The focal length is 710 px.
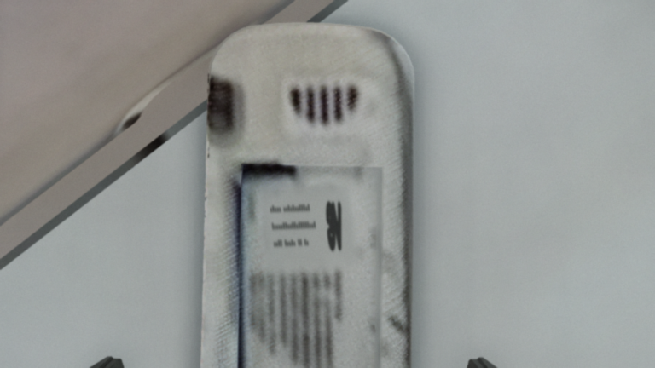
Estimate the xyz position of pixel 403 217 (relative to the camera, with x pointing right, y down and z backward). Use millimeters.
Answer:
(19, 8, -171)

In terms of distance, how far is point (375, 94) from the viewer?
0.17m

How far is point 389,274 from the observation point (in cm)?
17.0

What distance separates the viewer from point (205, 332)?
0.556 ft

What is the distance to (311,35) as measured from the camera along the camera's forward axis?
172 millimetres

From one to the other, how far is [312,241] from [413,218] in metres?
0.03

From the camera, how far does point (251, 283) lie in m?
0.17

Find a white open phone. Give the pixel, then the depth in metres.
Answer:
(351, 96), 0.172 metres

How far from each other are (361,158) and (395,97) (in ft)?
0.06

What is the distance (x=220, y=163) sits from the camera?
17.1 centimetres

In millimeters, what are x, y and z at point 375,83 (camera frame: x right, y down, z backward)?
(12, -25, -172)

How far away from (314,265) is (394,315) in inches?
0.90

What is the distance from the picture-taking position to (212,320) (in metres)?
0.17

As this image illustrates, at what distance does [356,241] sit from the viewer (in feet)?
0.57
